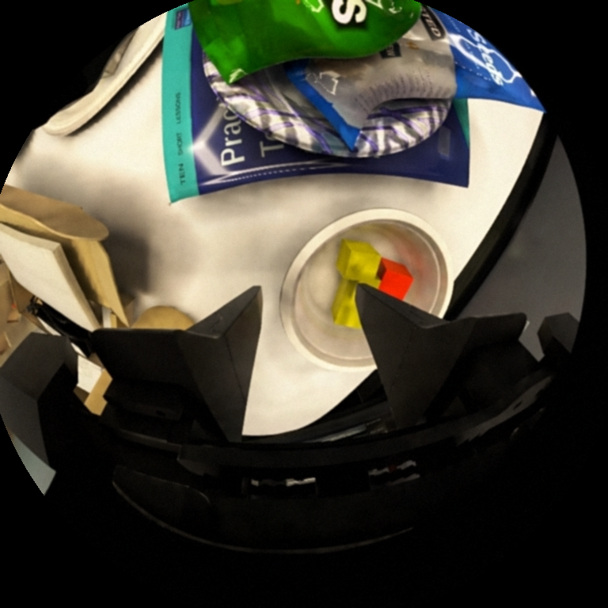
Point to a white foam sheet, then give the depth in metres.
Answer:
[64,293], 0.117 metres

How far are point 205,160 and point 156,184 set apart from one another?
3.25 inches

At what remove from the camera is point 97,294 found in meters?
0.151

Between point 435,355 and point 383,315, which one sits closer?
point 435,355

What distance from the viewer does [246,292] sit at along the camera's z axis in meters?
0.096

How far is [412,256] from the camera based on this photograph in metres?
0.195

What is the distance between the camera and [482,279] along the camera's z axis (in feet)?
3.661

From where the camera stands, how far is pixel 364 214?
0.133 m

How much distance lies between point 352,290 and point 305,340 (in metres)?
0.061

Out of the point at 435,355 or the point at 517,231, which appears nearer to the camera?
the point at 435,355

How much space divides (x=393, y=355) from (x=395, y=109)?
14.2cm

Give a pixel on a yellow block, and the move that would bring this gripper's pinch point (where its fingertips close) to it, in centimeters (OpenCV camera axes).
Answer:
[362, 268], offset (4.7, -2.5, 7.1)

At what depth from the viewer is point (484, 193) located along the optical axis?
17.9 cm

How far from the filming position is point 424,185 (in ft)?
0.581

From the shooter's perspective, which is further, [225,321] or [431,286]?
[431,286]

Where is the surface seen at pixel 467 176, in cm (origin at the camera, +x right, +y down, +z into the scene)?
(13.7, -10.7, 12.9)

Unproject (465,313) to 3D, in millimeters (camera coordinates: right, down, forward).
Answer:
(1045, 64, 1173)

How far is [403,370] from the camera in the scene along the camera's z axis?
0.233ft

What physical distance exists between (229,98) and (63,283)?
0.185 metres
